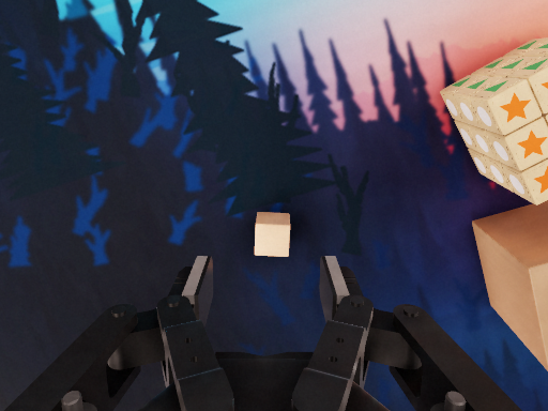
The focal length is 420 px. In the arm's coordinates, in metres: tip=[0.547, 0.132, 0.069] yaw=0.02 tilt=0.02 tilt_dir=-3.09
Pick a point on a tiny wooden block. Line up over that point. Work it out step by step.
Tiny wooden block: pixel (277, 244)
Going straight down, the gripper lands at: (268, 242)
Gap right in the image ≈ 0.005 m
Gap up in the image ≈ -0.001 m
Image right, in the arm's axes = (cos(yaw), sin(yaw)) = (cos(0.02), sin(0.02)) = (1.000, 0.020)
Image up, in the arm's axes = (-sin(yaw), cos(yaw)) = (-0.020, 1.000)
Move = gap right × image right + gap up × image up = 0.005 × (1.000, 0.020) + (-0.001) × (-0.020, 1.000) = (0.005, -0.001) m
Goal = tip + move = (0.547, 0.132) + (0.005, -0.001) = (0.552, 0.131) m
Distance to move = √(0.005² + (-0.001)²) = 0.005 m
Already lined up (within 0.02 m)? 0.005 < 0.02, so yes
